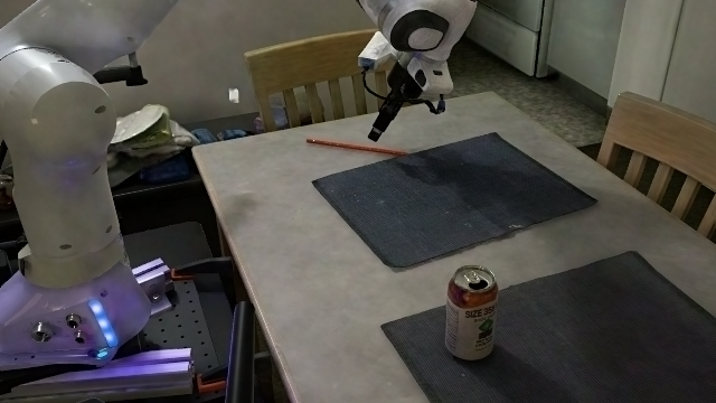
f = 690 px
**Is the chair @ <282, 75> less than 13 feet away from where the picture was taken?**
Yes

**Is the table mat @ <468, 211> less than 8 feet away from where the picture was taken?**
Yes

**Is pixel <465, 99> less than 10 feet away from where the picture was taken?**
Yes

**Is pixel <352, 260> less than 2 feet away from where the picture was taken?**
No

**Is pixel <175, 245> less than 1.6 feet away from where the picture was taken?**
No

